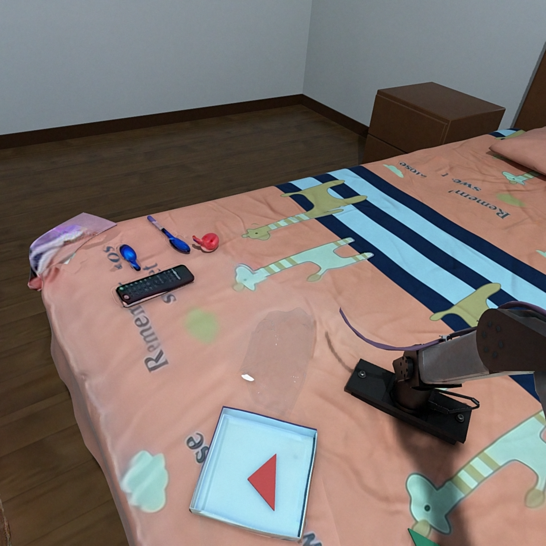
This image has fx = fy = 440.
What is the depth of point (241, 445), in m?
0.71
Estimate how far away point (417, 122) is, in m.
2.07
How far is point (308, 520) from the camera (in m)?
0.64
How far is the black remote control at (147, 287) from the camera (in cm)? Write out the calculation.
True span ≈ 16.7 cm
Edge pixels: (119, 298), (190, 271)
Span in pixels = √((190 - 119)² + (298 - 271)²) = 76 px
Distance from the camera = focal length × true span / span in pixels = 440 × 16.7 / 76 = 96.7 cm
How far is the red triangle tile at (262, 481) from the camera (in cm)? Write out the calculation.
True span ≈ 4.0 cm
Edge pixels: (249, 481), (275, 482)
Span in pixels = √((275 - 249)² + (482 - 481)²) = 26 px
Distance from the camera = focal length × true span / span in pixels = 440 × 4.0 / 26 = 67.7 cm
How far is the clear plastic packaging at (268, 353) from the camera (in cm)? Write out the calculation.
True span ≈ 12.5 cm
Edge pixels: (247, 346), (307, 368)
Span in pixels = √((307 - 247)² + (368 - 346)²) = 64 px
Distance from the camera = focal length × true span / span in pixels = 440 × 12.5 / 64 = 85.9 cm
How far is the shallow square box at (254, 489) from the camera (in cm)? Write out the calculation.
True span ≈ 17.3 cm
Edge pixels: (244, 530), (274, 418)
Span in pixels = √((274 - 244)² + (530 - 418)²) = 116 px
Distance from the camera = focal length × true span / span in pixels = 440 × 17.3 / 116 = 65.6 cm
